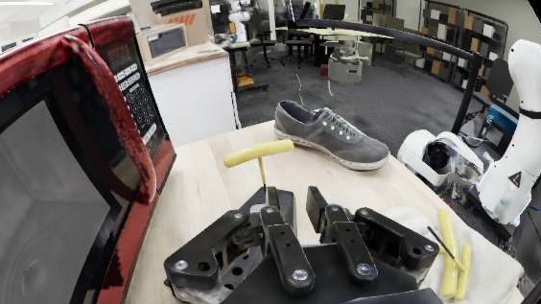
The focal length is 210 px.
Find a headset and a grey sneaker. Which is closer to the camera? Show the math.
Headset: at (422, 153), depth ≈ 42.7 cm
Grey sneaker: at (324, 138), depth ≈ 35.8 cm
Compare the depths: 35.8 < 42.7
Closer: grey sneaker
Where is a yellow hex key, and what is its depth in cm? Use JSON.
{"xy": [238, 154], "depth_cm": 22.3}
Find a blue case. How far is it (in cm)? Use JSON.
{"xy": [498, 119], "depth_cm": 44.4}
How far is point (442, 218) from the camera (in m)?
0.213
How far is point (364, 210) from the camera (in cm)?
12.2
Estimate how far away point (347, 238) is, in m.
0.089
